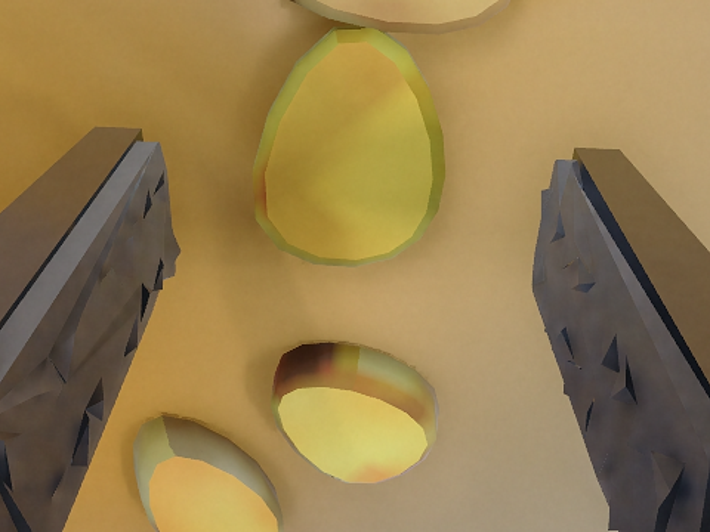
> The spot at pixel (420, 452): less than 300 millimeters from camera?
Yes.
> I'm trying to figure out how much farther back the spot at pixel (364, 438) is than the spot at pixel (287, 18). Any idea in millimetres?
About 26 millimeters.
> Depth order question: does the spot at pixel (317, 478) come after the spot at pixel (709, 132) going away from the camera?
Yes.
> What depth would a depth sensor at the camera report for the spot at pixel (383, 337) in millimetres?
About 109 millimeters.
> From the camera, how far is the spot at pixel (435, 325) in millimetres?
About 107 millimeters.
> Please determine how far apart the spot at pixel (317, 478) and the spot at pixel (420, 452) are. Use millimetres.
About 23 millimeters.
